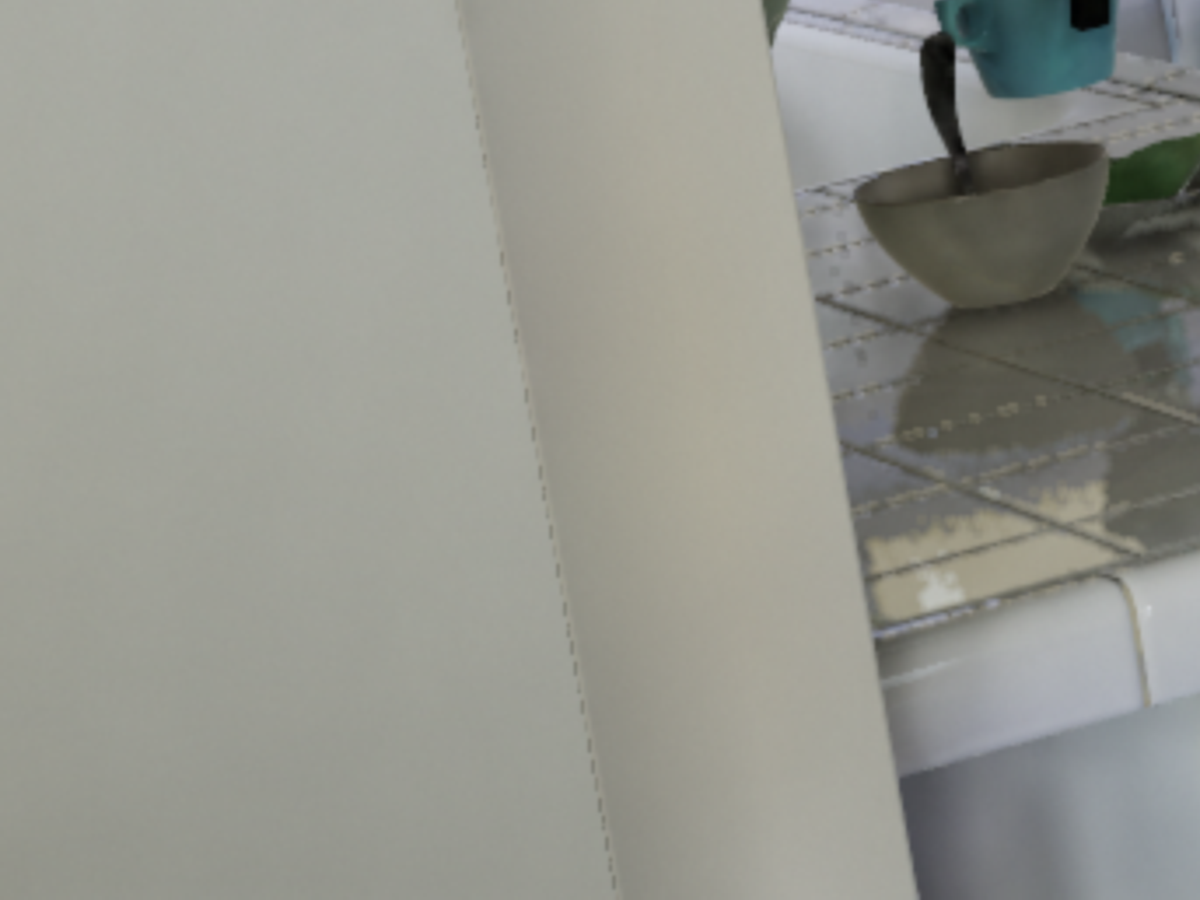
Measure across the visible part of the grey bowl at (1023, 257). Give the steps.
True size ~ 10.6 cm
Edge pixels: (882, 244), (1101, 208)
Apparent size = sqrt((1101 - 882)**2 + (244 - 208)**2) = 222 px
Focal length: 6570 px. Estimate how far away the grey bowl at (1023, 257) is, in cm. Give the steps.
Distance from the camera = focal length * true size / apparent size = 6570 * 10.6 / 222 = 313.7 cm
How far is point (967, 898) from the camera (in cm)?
255.9
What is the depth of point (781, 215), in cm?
246.1
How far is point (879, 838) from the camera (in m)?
2.489
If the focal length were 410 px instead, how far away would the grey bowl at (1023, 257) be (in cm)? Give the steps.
Distance from the camera = focal length * true size / apparent size = 410 * 10.6 / 222 = 19.6 cm
